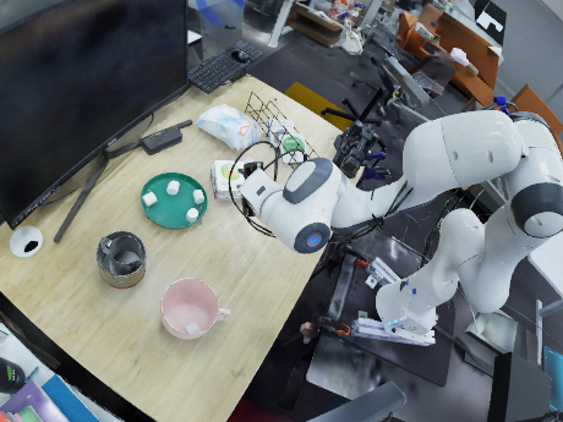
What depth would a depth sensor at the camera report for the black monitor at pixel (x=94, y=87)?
Looks like 713 millimeters.
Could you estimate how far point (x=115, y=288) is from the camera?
Maybe 719 millimeters.
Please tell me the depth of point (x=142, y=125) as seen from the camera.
Roughly 1031 millimeters from the viewpoint.
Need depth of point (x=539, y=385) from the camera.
1019 millimeters or so.
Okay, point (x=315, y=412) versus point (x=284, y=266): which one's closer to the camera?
Point (x=284, y=266) is the nearer one.
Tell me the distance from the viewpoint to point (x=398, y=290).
Around 906 millimeters.
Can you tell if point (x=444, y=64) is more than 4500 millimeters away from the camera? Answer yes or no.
no
